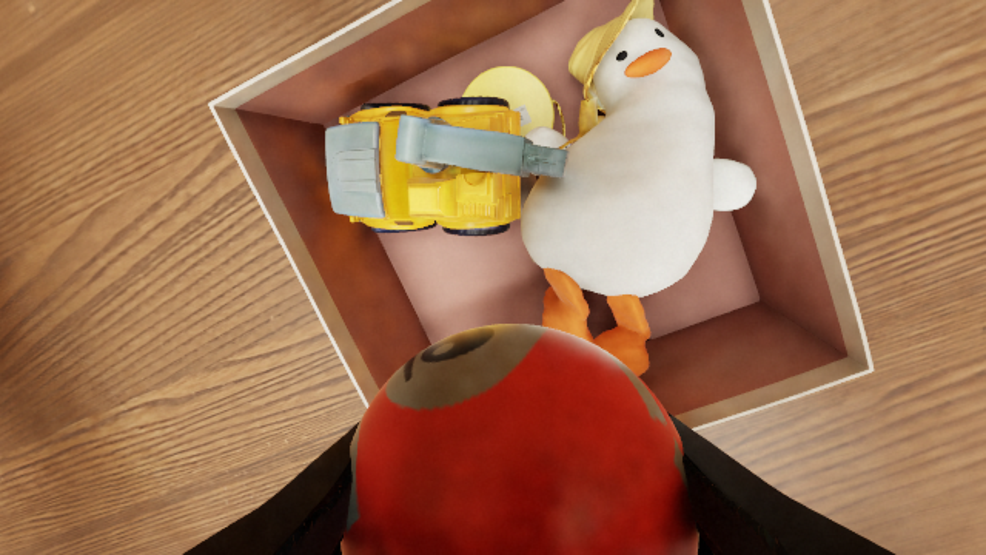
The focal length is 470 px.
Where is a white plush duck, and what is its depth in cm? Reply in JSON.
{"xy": [647, 232], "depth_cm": 17.5}
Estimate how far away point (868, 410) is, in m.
0.269
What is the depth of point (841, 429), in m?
0.273
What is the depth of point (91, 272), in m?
0.301
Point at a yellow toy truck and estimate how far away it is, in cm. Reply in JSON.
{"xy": [478, 185], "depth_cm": 18.8}
